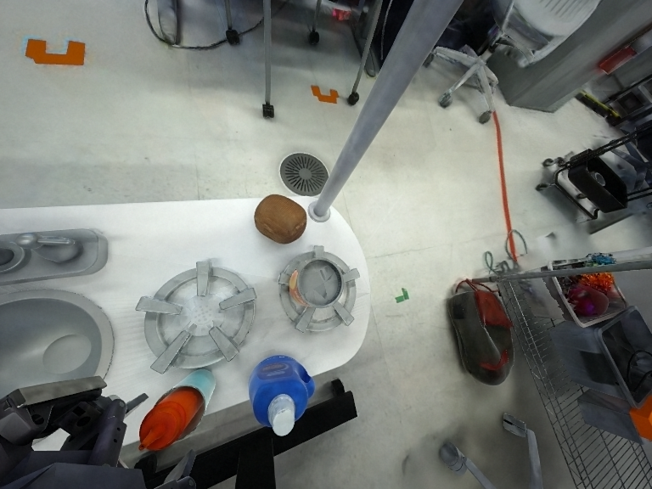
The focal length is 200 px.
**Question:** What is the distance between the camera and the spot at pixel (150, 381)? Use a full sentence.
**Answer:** The spot at pixel (150, 381) appears at a camera distance of 244 millimeters.

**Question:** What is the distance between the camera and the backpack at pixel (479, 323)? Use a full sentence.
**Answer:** The backpack at pixel (479, 323) appears at a camera distance of 802 millimeters.

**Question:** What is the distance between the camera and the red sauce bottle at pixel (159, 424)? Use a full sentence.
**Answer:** The red sauce bottle at pixel (159, 424) appears at a camera distance of 167 millimeters.

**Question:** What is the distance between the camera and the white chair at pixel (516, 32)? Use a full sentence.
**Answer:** The white chair at pixel (516, 32) appears at a camera distance of 1073 millimeters.

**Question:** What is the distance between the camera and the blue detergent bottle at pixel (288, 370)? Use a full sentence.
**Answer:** The blue detergent bottle at pixel (288, 370) appears at a camera distance of 236 millimeters.

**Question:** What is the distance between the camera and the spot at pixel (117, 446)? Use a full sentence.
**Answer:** The spot at pixel (117, 446) appears at a camera distance of 109 millimeters.

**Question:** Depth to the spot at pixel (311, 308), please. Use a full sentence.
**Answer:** Along the camera's viewing axis, the spot at pixel (311, 308) is 301 millimeters out.

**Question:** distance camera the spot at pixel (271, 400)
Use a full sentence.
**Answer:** The spot at pixel (271, 400) appears at a camera distance of 190 millimeters.

